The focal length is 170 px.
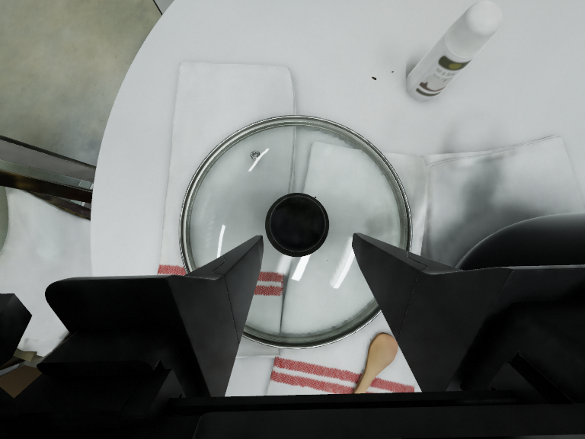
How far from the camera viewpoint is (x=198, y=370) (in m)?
0.05

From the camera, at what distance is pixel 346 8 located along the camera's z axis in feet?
0.71

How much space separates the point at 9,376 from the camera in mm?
782

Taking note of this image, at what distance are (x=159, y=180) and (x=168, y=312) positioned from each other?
0.22 m

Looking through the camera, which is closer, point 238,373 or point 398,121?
point 238,373

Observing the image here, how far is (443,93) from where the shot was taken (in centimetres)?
20.8

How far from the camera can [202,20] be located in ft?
0.71

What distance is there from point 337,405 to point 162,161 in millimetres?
258

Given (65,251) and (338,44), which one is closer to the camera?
(338,44)

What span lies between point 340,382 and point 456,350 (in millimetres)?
186

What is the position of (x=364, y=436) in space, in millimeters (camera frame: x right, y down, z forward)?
(10, 30, 23)

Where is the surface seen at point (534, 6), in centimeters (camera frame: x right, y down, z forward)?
(31.0, -27.3, 21.7)

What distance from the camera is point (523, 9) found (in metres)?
0.22

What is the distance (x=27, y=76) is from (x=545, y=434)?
2.00m

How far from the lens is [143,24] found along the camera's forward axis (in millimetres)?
989

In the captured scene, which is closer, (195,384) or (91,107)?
(195,384)

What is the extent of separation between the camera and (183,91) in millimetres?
201

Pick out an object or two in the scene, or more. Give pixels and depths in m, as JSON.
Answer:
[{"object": "white salt shaker", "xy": [478, 20], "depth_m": 0.139}, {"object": "small wooden spoon", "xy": [374, 366], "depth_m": 0.175}]
